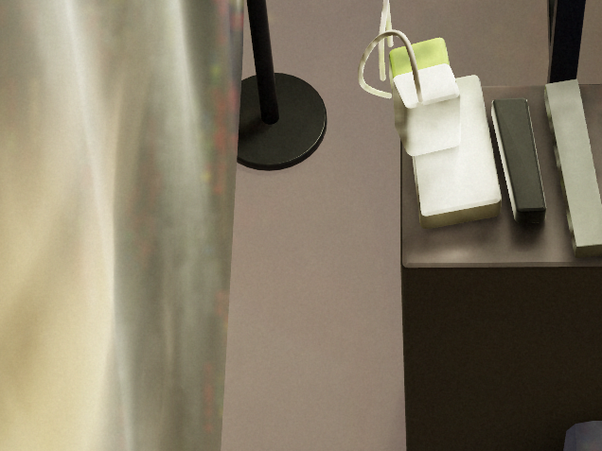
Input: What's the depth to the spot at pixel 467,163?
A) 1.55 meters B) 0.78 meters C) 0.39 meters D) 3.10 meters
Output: A
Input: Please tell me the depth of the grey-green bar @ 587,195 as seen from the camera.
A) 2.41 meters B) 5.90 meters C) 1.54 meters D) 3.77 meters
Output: C
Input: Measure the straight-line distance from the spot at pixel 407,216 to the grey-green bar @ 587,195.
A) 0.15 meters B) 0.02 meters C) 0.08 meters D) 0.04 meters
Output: A
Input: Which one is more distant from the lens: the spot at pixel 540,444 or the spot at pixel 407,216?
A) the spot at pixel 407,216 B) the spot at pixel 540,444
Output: B
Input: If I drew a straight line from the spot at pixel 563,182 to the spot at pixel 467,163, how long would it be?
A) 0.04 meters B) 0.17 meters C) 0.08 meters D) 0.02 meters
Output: C
